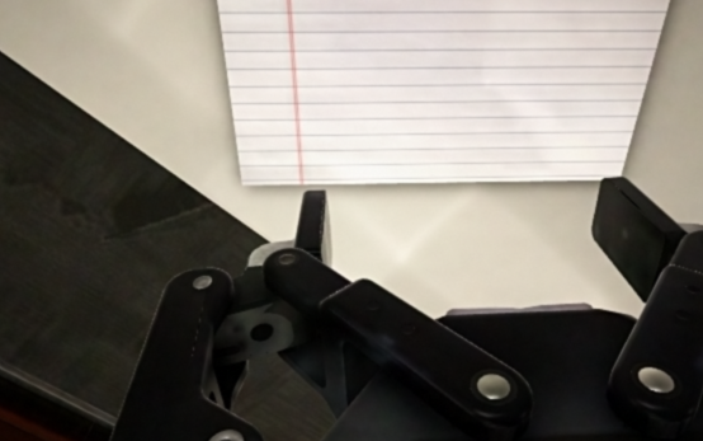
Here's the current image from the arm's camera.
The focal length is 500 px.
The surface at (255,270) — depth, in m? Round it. 0.12 m
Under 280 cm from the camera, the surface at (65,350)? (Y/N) Y
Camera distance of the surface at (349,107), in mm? 262 mm
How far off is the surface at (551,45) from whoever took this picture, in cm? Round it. 25 cm
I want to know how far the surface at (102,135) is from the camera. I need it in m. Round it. 1.39 m
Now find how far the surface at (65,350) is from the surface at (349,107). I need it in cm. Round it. 187 cm
